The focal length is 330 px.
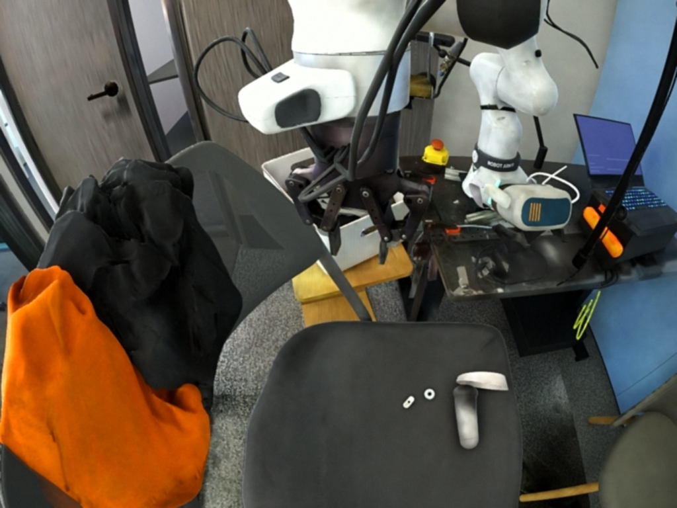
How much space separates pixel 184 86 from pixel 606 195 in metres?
1.602

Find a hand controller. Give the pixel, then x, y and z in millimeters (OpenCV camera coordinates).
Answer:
(461, 393), at (211, 240, 500)

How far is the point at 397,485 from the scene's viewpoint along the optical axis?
432mm

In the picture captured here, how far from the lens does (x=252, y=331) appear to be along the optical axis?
1477mm

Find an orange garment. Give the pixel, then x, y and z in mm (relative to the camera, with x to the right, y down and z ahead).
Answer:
(63,424), at (-189, 118, 145)

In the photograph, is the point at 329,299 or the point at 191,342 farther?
the point at 329,299

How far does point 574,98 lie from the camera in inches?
47.12

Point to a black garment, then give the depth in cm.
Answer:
(151, 214), 25.3 cm

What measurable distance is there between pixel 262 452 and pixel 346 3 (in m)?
0.607

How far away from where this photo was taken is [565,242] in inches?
23.51

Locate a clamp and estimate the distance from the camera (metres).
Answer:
(424, 251), 0.846 metres

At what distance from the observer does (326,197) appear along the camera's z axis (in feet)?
3.135

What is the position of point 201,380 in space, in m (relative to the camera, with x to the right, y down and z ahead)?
(-0.139, 0.128, 0.293)

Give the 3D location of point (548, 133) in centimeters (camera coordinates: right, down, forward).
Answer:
(108.7, -62.2, 136.7)

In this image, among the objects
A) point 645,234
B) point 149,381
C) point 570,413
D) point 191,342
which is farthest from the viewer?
point 570,413

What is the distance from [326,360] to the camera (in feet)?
1.950

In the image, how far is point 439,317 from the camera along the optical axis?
1.488m

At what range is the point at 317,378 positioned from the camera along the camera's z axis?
57.4 centimetres

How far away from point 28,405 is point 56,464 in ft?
0.163

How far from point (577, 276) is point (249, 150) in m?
1.316

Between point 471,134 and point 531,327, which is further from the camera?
point 471,134
